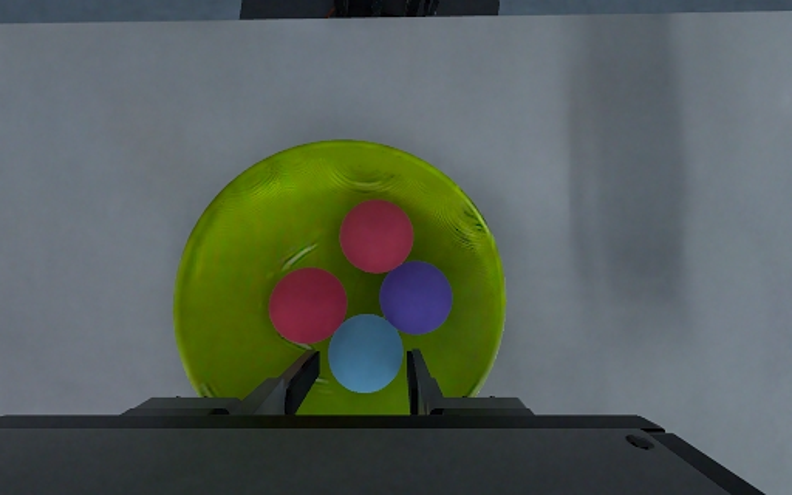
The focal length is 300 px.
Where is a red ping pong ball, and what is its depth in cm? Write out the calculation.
Pixel: (375, 229)
Endpoints: (339, 236), (413, 236)
Apparent size = 413 - 339 = 74 px
True size ≈ 3.7 cm
Distance = focal length * true size / apparent size = 300 * 3.7 / 74 = 15.0 cm
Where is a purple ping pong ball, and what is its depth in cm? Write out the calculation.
Pixel: (419, 286)
Endpoints: (379, 297), (451, 297)
Apparent size = 451 - 379 = 72 px
True size ≈ 3.7 cm
Distance = focal length * true size / apparent size = 300 * 3.7 / 72 = 15.4 cm
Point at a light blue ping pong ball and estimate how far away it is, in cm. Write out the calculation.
Pixel: (373, 358)
Endpoints: (338, 326), (392, 380)
Apparent size = sqrt((392 - 338)^2 + (380 - 326)^2) = 76 px
True size ≈ 3.8 cm
Distance = focal length * true size / apparent size = 300 * 3.8 / 76 = 15.0 cm
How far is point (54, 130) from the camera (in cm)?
16.3
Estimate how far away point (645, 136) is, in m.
0.213
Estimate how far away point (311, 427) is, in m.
0.065
